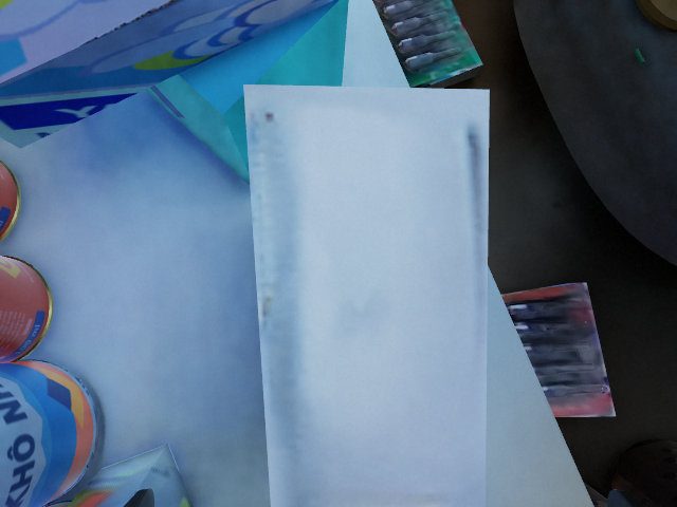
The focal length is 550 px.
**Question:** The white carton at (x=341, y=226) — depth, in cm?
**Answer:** That's 13.6 centimeters.

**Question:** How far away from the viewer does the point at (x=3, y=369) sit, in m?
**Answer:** Maybe 0.226 meters.

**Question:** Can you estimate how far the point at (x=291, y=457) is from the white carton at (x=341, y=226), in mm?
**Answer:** About 57 millimeters, straight-line.

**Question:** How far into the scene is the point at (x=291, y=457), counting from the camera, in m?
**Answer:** Close to 0.128 meters.

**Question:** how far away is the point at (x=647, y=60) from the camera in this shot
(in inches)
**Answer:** I'd say 16.7 inches.

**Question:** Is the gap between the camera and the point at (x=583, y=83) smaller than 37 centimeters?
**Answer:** no

